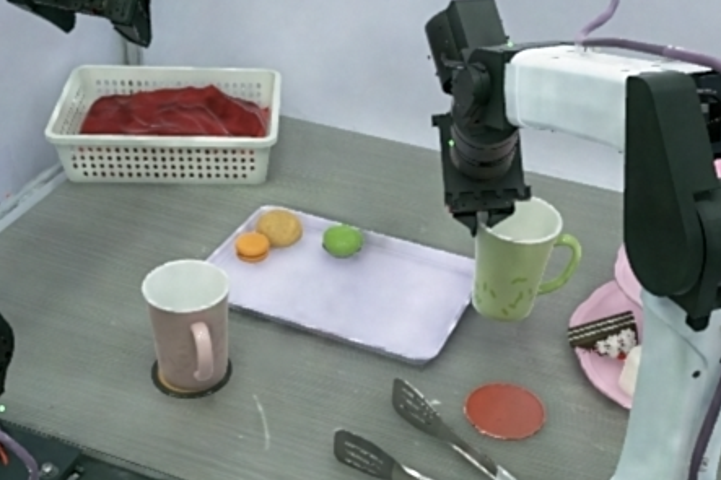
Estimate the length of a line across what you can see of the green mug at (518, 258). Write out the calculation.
Physical span ≈ 10.3 cm
Opposite edges: (475, 256), (577, 263)
Span in the image = √((577 − 475)² + (263 − 256)²) = 102 px
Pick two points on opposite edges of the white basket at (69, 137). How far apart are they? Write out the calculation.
Physical span ≈ 29.7 cm
Opposite edges: (48, 122), (277, 126)
Span in the image = √((277 − 48)² + (126 − 122)²) = 229 px
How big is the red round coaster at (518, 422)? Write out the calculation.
Physical span ≈ 8.3 cm
Opposite edges: (463, 411), (544, 411)
Span in the image = 544 − 463 = 81 px
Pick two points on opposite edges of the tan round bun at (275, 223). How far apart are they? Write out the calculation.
Physical span ≈ 5.5 cm
Opposite edges: (265, 211), (294, 244)
Span in the image = √((294 − 265)² + (244 − 211)²) = 44 px
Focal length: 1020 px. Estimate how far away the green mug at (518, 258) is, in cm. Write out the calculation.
Depth = focal length × physical span ÷ span in the image = 1020 × 10.3 ÷ 102 = 103.0 cm
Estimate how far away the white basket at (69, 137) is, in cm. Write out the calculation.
Depth = focal length × physical span ÷ span in the image = 1020 × 29.7 ÷ 229 = 132.3 cm
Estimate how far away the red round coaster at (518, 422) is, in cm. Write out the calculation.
Depth = focal length × physical span ÷ span in the image = 1020 × 8.3 ÷ 81 = 104.5 cm
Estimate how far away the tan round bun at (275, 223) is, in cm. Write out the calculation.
Depth = focal length × physical span ÷ span in the image = 1020 × 5.5 ÷ 44 = 127.5 cm
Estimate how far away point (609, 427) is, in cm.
102.8
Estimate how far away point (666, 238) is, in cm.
56.7
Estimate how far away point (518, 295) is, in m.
1.03
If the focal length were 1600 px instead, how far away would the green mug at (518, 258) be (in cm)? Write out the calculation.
Depth = focal length × physical span ÷ span in the image = 1600 × 10.3 ÷ 102 = 161.6 cm
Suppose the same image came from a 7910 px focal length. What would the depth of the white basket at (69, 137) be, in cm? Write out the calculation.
Depth = focal length × physical span ÷ span in the image = 7910 × 29.7 ÷ 229 = 1025.9 cm
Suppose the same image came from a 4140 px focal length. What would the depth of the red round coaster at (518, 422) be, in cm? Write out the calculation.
Depth = focal length × physical span ÷ span in the image = 4140 × 8.3 ÷ 81 = 424.2 cm
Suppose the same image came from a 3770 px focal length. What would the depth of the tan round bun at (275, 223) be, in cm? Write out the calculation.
Depth = focal length × physical span ÷ span in the image = 3770 × 5.5 ÷ 44 = 471.2 cm
